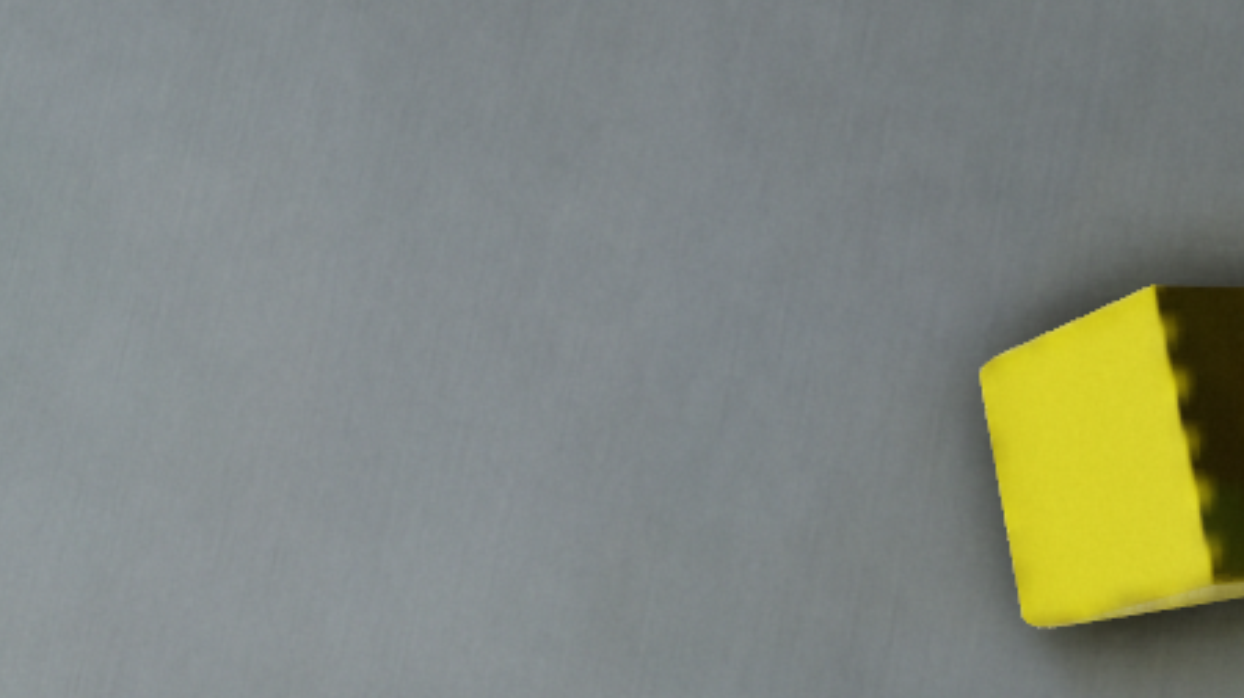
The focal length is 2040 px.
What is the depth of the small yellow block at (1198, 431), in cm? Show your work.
Real span ~ 3.0 cm
Edge pixels: (1174, 284), (1226, 598)
Span in pixels = sqrt((1226 - 1174)**2 + (598 - 284)**2) = 318 px
Depth = focal length * real span / span in pixels = 2040 * 3.0 / 318 = 19.2 cm
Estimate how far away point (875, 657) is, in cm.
21.2
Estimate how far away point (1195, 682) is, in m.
0.20
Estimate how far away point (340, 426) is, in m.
0.24
